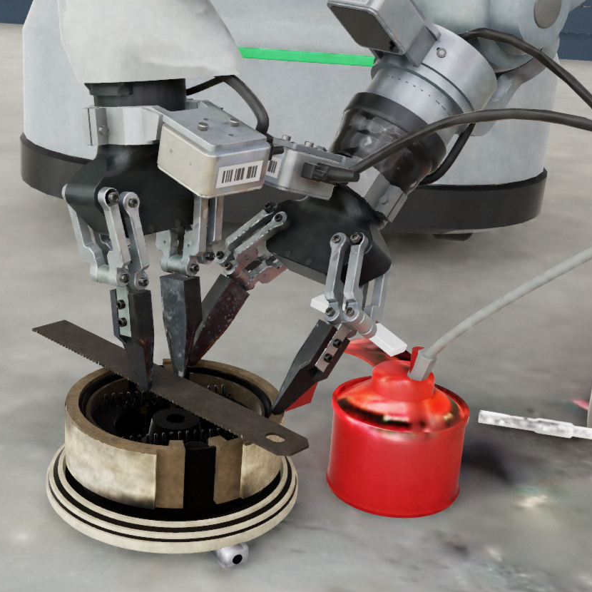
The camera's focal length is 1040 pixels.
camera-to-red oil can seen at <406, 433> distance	0.613 metres
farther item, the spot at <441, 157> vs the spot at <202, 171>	The spot at <441, 157>
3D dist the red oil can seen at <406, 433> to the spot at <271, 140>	0.195 metres
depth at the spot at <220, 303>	0.653 metres
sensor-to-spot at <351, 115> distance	0.634 metres
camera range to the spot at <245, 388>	0.639 metres
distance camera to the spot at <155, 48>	0.516 metres
